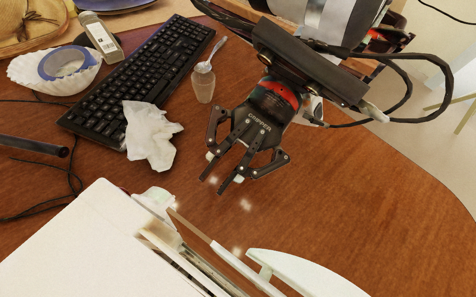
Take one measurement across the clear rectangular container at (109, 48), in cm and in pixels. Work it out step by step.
True span ≈ 4.9 cm
Opposite edges: (93, 45), (111, 33)
Apparent span = sqrt((111 - 93)^2 + (45 - 33)^2) = 22 px
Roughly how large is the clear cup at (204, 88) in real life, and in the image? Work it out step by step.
True span ≈ 7.4 cm
Opposite edges: (201, 68), (207, 102)
Apparent span = sqrt((207 - 201)^2 + (102 - 68)^2) = 35 px
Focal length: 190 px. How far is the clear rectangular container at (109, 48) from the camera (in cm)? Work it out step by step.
Depth = focal length * true span / apparent span = 190 * 4.9 / 22 = 42.3 cm
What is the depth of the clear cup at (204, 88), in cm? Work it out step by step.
Depth = focal length * true span / apparent span = 190 * 7.4 / 35 = 40.2 cm
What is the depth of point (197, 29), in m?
0.56
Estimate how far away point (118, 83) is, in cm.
42.0
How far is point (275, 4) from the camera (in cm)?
24.6
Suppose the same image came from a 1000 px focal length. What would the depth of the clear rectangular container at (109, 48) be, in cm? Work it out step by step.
Depth = focal length * true span / apparent span = 1000 * 4.9 / 22 = 222.7 cm
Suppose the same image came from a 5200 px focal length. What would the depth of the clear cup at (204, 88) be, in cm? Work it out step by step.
Depth = focal length * true span / apparent span = 5200 * 7.4 / 35 = 1099.4 cm
